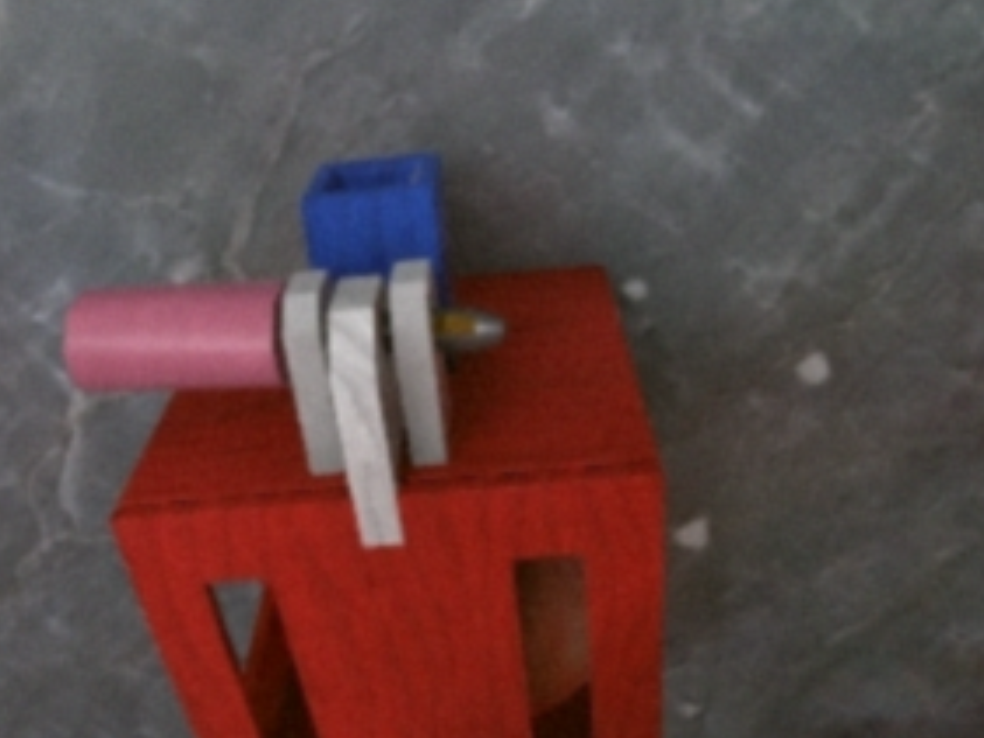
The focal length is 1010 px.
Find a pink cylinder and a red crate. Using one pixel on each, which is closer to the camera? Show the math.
Pink cylinder: at (169, 330), depth ≈ 12.5 cm
Red crate: at (337, 669), depth ≈ 14.6 cm
Compare the depths: 12.5 < 14.6
Closer: pink cylinder
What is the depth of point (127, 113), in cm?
16.7
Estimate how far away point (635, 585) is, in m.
0.142
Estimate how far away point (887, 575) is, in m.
0.245
